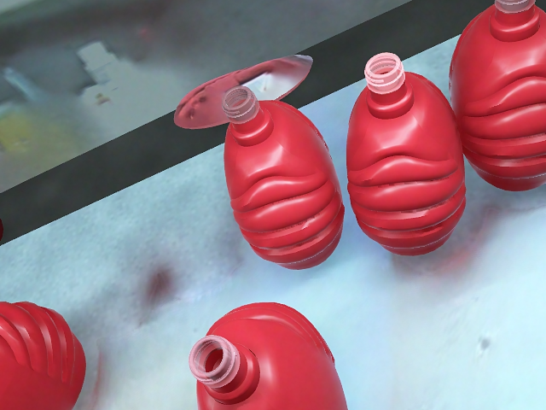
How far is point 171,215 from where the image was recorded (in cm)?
54.5

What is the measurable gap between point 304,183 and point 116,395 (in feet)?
0.801

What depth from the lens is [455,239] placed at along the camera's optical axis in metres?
0.435

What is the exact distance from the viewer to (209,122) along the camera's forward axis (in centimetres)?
73.4

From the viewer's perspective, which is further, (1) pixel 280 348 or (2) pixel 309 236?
(2) pixel 309 236

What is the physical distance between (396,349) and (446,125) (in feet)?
0.547

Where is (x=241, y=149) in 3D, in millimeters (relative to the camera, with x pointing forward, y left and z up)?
(386, 22, 40)

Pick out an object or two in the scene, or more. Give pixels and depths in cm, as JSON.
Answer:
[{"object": "bottle", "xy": [300, 212], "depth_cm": 38.7}]

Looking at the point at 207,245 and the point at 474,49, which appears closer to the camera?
the point at 474,49

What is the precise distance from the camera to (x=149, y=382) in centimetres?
45.5

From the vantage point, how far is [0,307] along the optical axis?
420mm

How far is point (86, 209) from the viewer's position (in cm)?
59.0

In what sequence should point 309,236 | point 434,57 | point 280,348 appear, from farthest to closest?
1. point 434,57
2. point 309,236
3. point 280,348

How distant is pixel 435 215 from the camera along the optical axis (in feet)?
1.214

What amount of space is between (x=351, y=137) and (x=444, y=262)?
12.9 cm

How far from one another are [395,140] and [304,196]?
77mm

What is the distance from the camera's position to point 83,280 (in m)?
0.538

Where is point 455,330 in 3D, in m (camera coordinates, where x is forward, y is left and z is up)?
(0.397, -0.133, -0.092)
